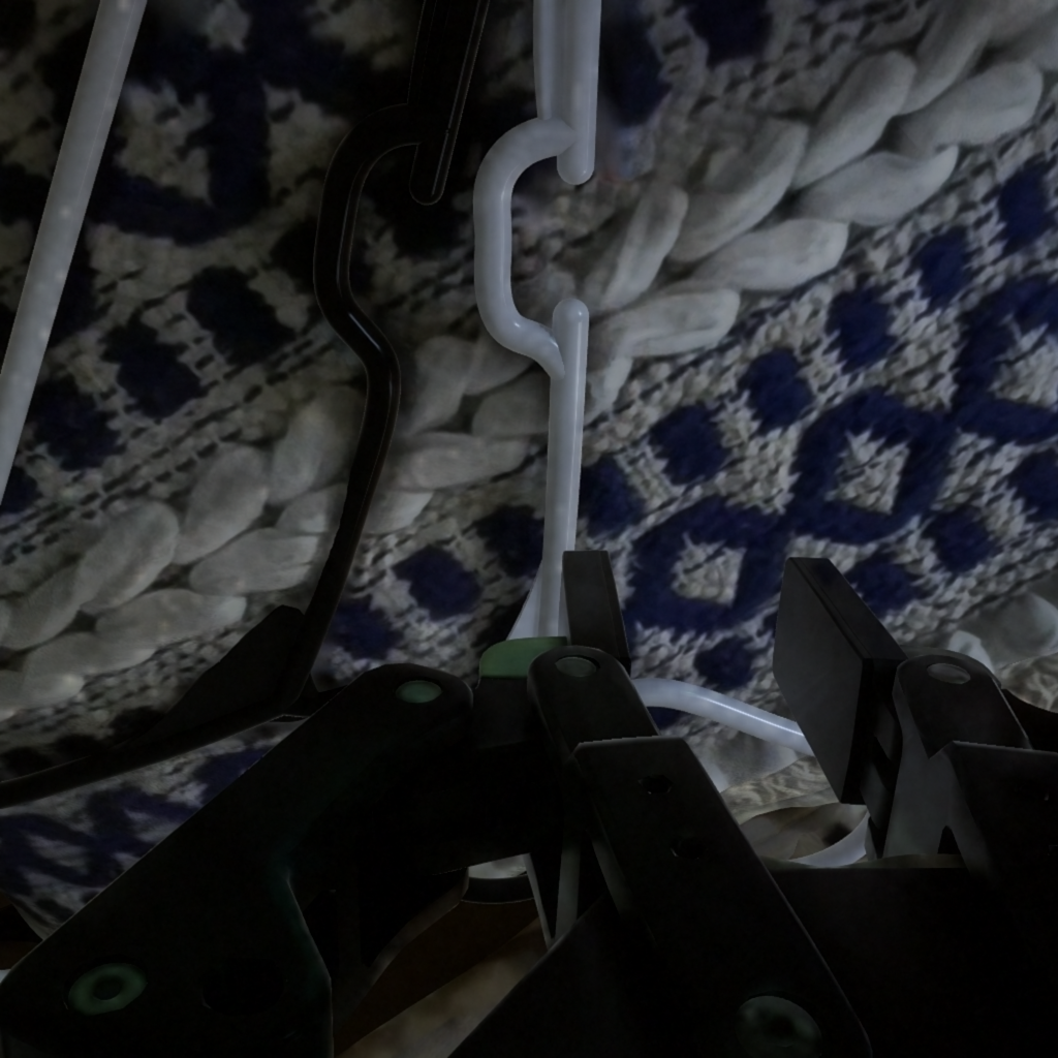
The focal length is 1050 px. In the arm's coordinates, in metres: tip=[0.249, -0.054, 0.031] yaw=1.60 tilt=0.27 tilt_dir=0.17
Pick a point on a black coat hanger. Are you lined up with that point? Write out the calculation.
Black coat hanger: at (437, 83)
Spot straight below the gripper: (639, 425)
Offset right in the picture ≈ -0.041 m
Offset up in the picture ≈ 0.067 m
Picture right, in the arm's axes = (cos(yaw), sin(yaw)) = (cos(1.60), sin(1.60)) = (-0.029, 1.000)
Picture up, in the arm's axes = (-sin(yaw), cos(yaw)) = (-1.000, -0.029)
Move = offset right × picture right + offset up × picture up = -0.041 × (-0.029, 1.000) + 0.067 × (-1.000, -0.029) = (-0.066, -0.043) m
Target = tip + move = (0.249, -0.054) + (-0.066, -0.043) = (0.183, -0.097) m
Length of the move = √((-0.066)² + (-0.043)²) = 0.079 m
Lined up (within 0.02 m)? 0.079 ≥ 0.02, so no
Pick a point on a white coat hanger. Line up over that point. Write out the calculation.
White coat hanger: at (565, 111)
Spot straight below the gripper: (639, 425)
Offset right in the picture ≈ -0.020 m
Offset up in the picture ≈ 0.065 m
Picture right, in the arm's axes = (cos(yaw), sin(yaw)) = (cos(1.60), sin(1.60)) = (-0.029, 1.000)
Picture up, in the arm's axes = (-sin(yaw), cos(yaw)) = (-1.000, -0.029)
Move = offset right × picture right + offset up × picture up = -0.020 × (-0.029, 1.000) + 0.065 × (-1.000, -0.029) = (-0.064, -0.022) m
Target = tip + move = (0.249, -0.054) + (-0.064, -0.022) = (0.185, -0.076) m
Length of the move = √((-0.064)² + (-0.022)²) = 0.068 m
Lined up to begin with (within 0.02 m)? 0.068 ≥ 0.02, so no
